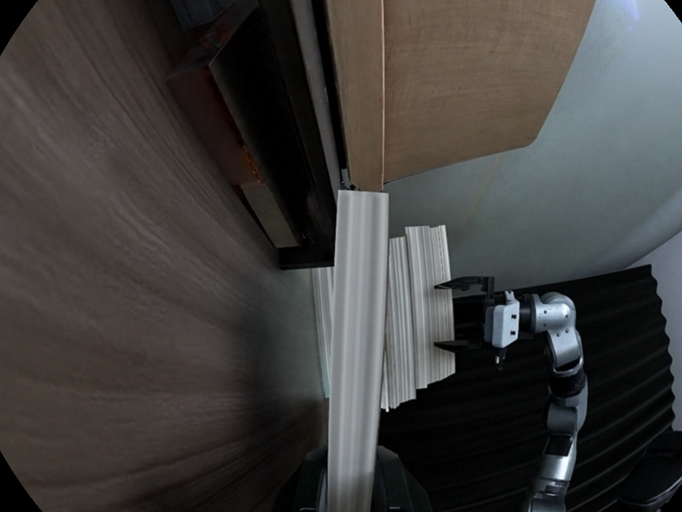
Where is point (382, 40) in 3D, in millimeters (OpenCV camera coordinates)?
(24, -131, 132)

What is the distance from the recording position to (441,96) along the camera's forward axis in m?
0.196

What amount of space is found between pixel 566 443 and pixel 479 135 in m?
0.467

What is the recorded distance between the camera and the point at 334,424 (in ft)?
0.269

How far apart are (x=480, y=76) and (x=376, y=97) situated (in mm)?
104

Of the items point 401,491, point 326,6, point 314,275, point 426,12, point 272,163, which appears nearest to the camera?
point 401,491

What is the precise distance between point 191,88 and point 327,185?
0.099 meters

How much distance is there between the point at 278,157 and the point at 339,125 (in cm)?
5.4

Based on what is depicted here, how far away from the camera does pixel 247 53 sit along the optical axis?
0.443 ft

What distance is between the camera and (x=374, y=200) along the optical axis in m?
0.087

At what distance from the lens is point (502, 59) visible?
0.166 meters

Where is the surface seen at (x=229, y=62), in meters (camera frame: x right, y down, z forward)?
(-0.060, -0.101, 0.114)

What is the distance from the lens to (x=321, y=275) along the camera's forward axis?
1.497 feet

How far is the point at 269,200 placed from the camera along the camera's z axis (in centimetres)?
20.2

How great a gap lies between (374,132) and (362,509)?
0.233 m

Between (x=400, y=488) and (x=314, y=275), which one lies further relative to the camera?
(x=314, y=275)

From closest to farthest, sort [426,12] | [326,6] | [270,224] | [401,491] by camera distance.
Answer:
[401,491]
[326,6]
[426,12]
[270,224]

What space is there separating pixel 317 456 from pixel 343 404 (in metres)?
0.034

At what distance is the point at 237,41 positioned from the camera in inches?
4.70

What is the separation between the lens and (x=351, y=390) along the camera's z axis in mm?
83

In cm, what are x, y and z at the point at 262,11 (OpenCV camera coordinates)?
(-2.9, -8.8, 7.0)
